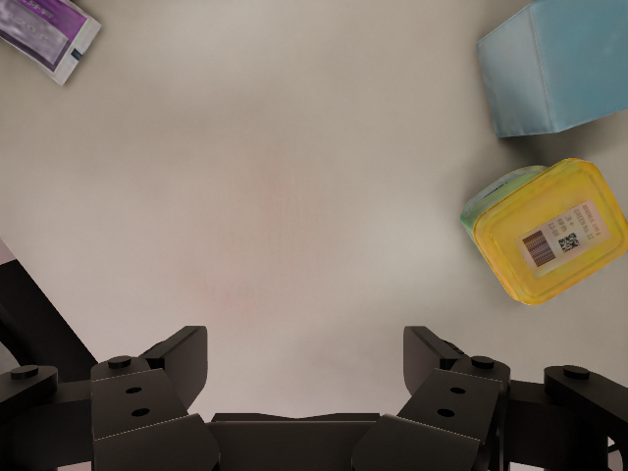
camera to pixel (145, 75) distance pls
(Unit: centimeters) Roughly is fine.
26 cm

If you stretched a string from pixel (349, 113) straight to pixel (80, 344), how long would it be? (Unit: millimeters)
337 mm

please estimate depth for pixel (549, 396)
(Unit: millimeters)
81 mm

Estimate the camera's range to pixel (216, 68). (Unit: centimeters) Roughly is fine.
26 cm

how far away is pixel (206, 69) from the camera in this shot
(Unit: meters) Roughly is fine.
0.26 m

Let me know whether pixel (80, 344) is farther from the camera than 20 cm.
Yes

